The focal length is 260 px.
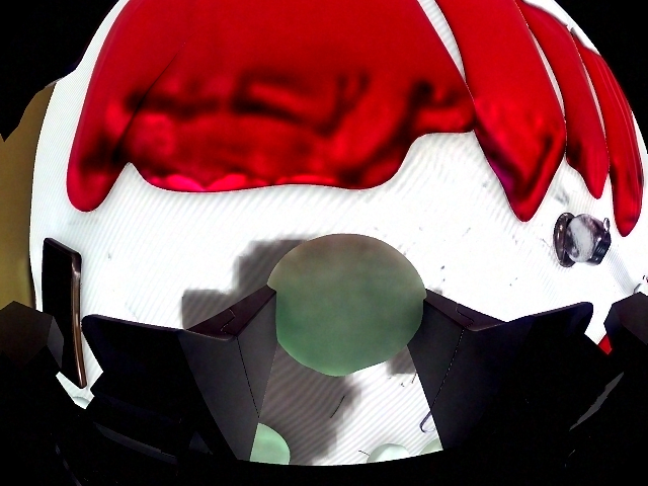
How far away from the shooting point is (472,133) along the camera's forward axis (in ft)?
0.582

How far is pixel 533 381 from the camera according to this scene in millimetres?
35

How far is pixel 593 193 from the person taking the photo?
17.7 cm

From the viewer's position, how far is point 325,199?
6.95 inches

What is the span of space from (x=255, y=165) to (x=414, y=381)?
0.667ft

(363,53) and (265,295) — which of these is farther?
(363,53)

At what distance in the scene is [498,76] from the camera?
0.164 metres

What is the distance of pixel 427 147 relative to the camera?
0.177 meters

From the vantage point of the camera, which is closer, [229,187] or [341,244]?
[341,244]

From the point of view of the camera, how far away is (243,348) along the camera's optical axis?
6.1 centimetres

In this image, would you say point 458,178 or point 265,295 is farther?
point 458,178

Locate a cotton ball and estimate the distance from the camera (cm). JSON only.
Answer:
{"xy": [350, 277], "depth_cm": 8.2}

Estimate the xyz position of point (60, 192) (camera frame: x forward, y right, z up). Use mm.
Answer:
(171, -290, 55)

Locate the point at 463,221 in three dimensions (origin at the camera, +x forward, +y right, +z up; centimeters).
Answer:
(17.8, 10.8, 1.7)

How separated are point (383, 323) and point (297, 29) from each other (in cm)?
19.1

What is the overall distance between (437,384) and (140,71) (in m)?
0.271

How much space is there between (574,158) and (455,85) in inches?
6.81

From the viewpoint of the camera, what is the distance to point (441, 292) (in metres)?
0.179
